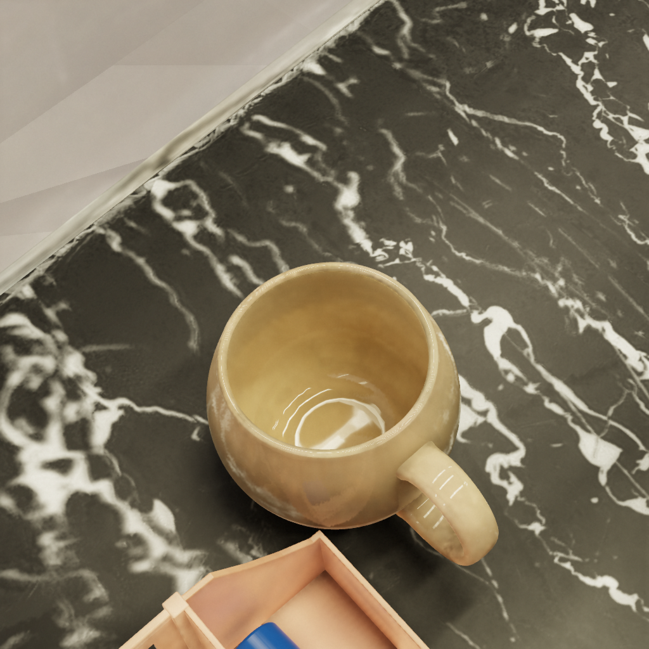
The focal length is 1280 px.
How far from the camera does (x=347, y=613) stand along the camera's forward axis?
0.530m

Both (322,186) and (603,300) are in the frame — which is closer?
(603,300)

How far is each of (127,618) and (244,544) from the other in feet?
0.191

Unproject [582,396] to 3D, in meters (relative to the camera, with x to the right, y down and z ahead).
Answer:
(0.115, 0.032, 0.572)

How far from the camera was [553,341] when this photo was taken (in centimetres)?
58.6

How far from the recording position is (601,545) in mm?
539

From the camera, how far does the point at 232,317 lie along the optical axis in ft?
1.639

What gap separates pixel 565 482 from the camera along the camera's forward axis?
0.553m

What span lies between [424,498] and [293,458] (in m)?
0.072

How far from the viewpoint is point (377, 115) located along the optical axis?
2.141 feet

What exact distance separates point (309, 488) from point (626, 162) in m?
0.255

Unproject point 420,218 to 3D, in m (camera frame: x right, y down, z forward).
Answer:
(0.047, -0.052, 0.622)

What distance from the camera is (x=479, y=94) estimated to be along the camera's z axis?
2.148 feet

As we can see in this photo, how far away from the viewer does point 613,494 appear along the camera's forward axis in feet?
1.802

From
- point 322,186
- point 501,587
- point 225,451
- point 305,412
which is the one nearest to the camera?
point 225,451

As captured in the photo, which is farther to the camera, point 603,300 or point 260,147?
point 260,147

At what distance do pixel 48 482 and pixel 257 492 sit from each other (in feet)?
0.385
